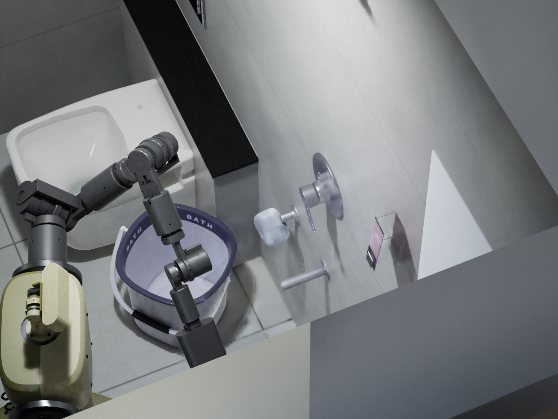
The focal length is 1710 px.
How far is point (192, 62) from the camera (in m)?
5.150
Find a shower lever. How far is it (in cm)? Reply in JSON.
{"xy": [307, 194], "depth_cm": 427.4}
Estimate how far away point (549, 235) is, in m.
2.459
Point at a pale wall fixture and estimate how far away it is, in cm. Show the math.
Location: (271, 231)
Edge pixels: (259, 233), (298, 213)
Size in the image = √((298 - 259)² + (233 - 213)²) = 44 px
Actual size ≈ 12.4 cm
Depth = focal length × actual size / size in the image = 1710 × 12.4 / 44 = 481.9 cm
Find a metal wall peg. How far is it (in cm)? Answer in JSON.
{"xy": [290, 281], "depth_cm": 462.5}
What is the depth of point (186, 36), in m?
5.204
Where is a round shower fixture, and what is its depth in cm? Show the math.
Location: (321, 165)
Edge pixels: (313, 154), (337, 216)
Size in the image = √((337 - 313)² + (216 - 154)²) = 66 px
Actual size ≈ 16.7 cm
Depth = focal length × actual size / size in the image = 1710 × 16.7 / 66 = 432.7 cm
